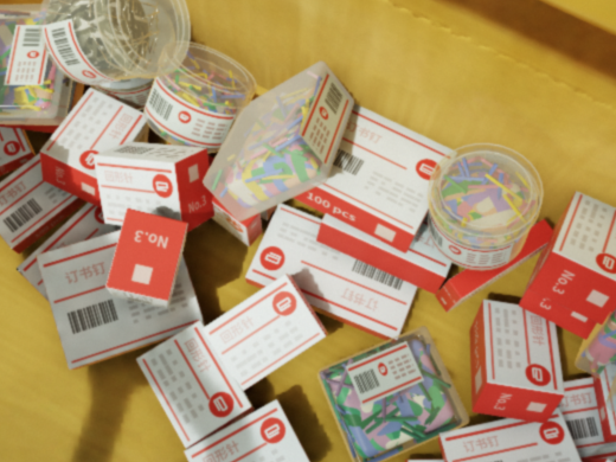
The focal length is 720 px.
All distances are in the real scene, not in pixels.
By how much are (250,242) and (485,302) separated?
13.3 cm

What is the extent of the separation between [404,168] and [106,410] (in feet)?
0.673

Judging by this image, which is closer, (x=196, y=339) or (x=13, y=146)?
(x=196, y=339)

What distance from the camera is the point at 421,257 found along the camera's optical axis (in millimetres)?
379

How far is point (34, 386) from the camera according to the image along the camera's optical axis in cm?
38.8

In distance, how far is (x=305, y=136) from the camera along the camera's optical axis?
33.7cm

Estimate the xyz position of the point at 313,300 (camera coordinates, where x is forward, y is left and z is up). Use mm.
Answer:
(393, -3, -38)

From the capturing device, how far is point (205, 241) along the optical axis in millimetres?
415

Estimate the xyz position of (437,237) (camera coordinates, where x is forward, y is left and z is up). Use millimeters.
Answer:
(368, -66, -3)

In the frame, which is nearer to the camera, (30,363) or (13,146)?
(30,363)

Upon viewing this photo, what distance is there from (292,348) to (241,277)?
0.063 meters

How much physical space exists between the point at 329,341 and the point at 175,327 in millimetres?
85

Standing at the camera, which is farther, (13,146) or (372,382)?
(13,146)

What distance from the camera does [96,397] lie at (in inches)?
15.25

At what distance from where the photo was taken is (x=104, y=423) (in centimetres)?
38.3

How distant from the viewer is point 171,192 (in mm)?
358

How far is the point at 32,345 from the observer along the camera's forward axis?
395 millimetres
